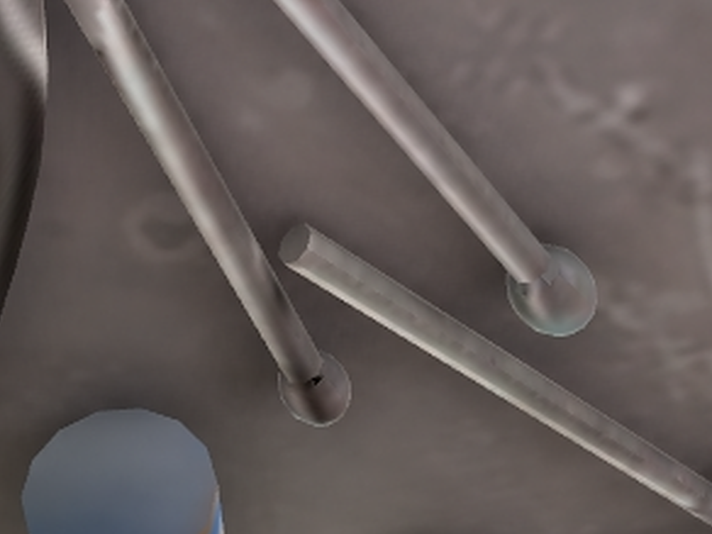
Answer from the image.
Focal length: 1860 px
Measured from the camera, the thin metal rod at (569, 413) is 4.3in away.
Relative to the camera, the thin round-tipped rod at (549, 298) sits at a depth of 3.9in.
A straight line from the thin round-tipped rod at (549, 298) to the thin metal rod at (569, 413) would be 0.6in long.
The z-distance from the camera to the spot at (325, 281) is 3.9in.
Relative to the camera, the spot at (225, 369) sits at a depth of 4.3in.
